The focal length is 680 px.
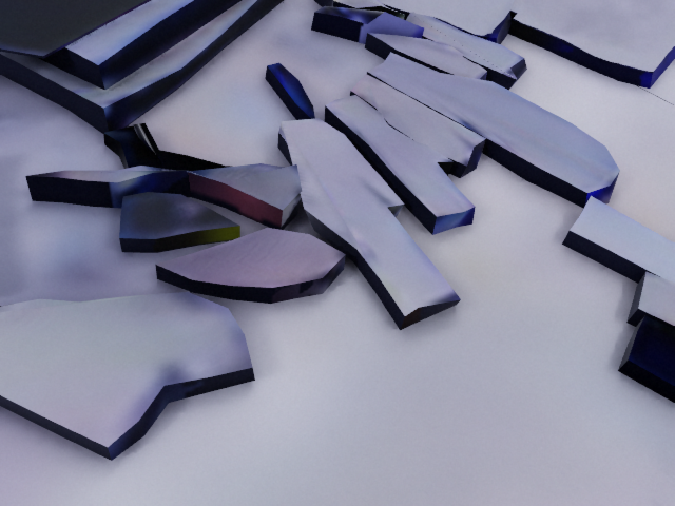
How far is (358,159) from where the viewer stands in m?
0.738

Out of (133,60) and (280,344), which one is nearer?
(280,344)

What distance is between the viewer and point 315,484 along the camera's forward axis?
51.6 centimetres

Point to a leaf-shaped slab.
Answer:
[254, 278]

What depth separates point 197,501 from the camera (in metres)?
0.497

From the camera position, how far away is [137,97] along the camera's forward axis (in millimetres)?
758

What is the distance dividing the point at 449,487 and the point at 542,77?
2.023ft

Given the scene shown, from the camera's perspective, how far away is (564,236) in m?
0.726

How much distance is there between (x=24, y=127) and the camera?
0.744 metres

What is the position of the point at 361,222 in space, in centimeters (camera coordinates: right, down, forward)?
(2.3, -3.0, 66.5)

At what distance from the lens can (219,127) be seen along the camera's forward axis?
0.782 m

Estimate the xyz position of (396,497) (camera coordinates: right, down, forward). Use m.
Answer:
(0.045, 0.186, 0.516)

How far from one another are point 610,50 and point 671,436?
1.921 feet

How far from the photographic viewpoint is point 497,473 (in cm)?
53.8

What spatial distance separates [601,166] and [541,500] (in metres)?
0.403

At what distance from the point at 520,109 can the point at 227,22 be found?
0.387 meters

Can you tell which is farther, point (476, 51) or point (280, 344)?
point (476, 51)

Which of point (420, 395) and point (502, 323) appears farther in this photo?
point (502, 323)
